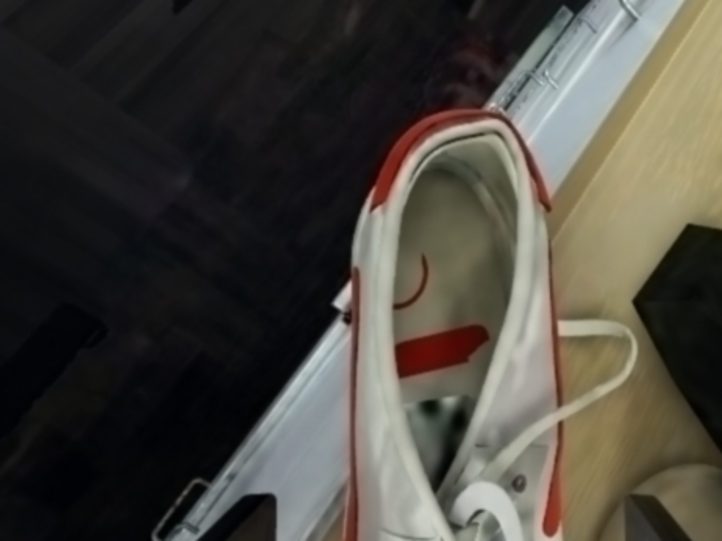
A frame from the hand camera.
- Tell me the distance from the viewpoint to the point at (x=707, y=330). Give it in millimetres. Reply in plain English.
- 166 millimeters, roughly.
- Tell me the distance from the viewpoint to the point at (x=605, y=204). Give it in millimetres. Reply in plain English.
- 195 millimeters, roughly.
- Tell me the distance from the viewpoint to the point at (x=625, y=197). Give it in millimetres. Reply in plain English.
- 196 millimeters, roughly.
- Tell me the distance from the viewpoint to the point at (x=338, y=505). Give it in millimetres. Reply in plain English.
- 228 millimeters, roughly.
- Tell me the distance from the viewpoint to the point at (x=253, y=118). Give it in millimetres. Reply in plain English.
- 1056 millimeters, roughly.
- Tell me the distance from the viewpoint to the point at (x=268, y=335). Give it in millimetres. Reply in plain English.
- 1034 millimeters, roughly.
